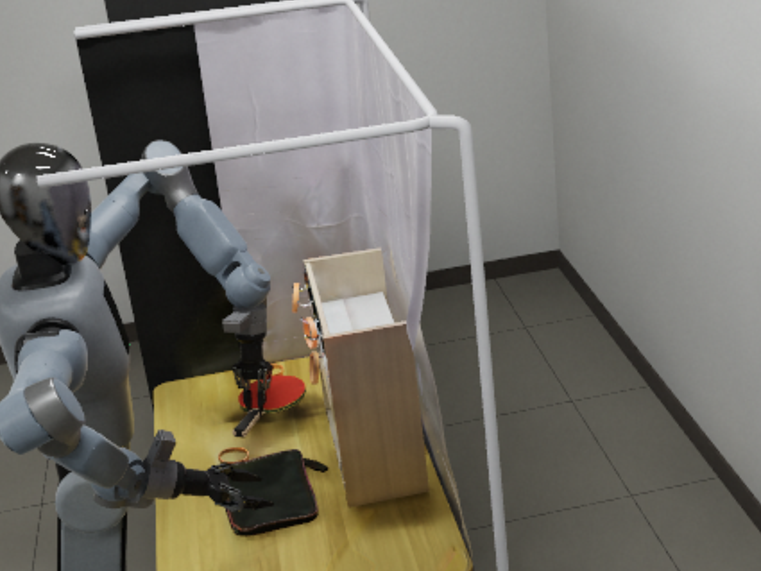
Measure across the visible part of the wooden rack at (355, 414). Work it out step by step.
Actual size ~ 56.9 cm
Opposite edges: (337, 254), (395, 497)
Size in the image = sqrt((395 - 337)**2 + (497 - 254)**2) = 250 px
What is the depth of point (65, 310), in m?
2.347
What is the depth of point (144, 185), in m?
2.830
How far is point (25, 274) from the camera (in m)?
2.388
